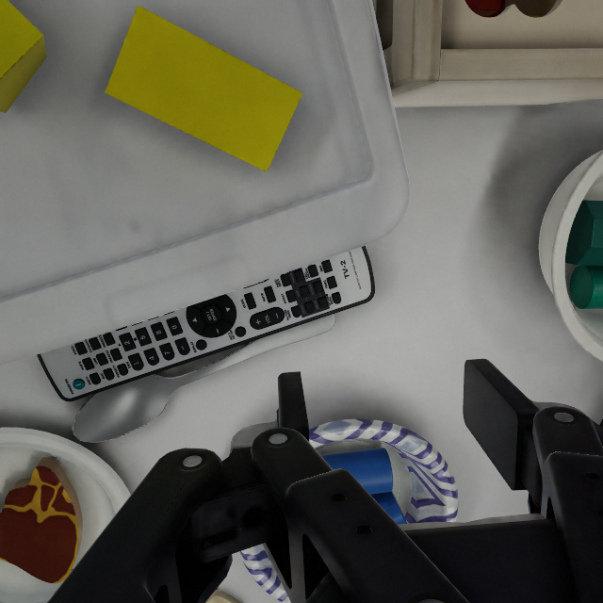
Give me the in-plane correction for aiming the gripper at the yellow block at column 203, row 100. -> Move 5.5 cm left and 8.8 cm up.
Give me the in-plane correction for aiming the gripper at the toy steak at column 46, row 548. -> Move 18.7 cm left and 18.8 cm down.
Give me the in-plane correction for aiming the gripper at the point at column 381, row 403. -> Move 4.3 cm right and 10.2 cm down.
Give me the in-plane correction for aiming the gripper at the point at column 129, row 139. -> Move 8.5 cm left and 7.5 cm up.
